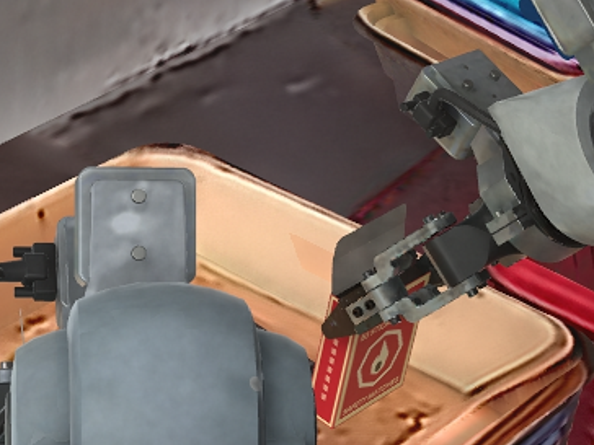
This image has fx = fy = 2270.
Input: Using depth, how far is the spot at pixel <461, 61> from the spot at pixel <162, 325>?
[a] 39.6 cm [b] 20.6 cm [c] 10.7 cm
Output: [a] 39.6 cm
Input: How much distance separates the camera from the spot at pixel <247, 299>?
[a] 68.1 cm [b] 142.2 cm
Output: [b] 142.2 cm
Input: Need the farther of the spot at pixel <461, 61> and the spot at pixel <255, 409> from the camera.
[a] the spot at pixel <255, 409> [b] the spot at pixel <461, 61>
Output: [b] the spot at pixel <461, 61>
Input: From the camera, how far is the spot at pixel <384, 339>?
[a] 115.5 cm [b] 215.6 cm
Output: [a] 115.5 cm
Input: Which lies at a shorter distance from the camera: the spot at pixel <162, 325> or the spot at pixel <436, 124>?
[a] the spot at pixel <162, 325> [b] the spot at pixel <436, 124>
Output: [a] the spot at pixel <162, 325>
Input: Give me the range from the camera to the spot at pixel <23, 372>.
[a] 143.3 cm [b] 70.8 cm
Output: [b] 70.8 cm
Input: Between the spot at pixel <23, 372> and the spot at pixel <436, 124>, what's the distance?
[a] 37.7 cm [b] 21.4 cm
Output: [a] 37.7 cm
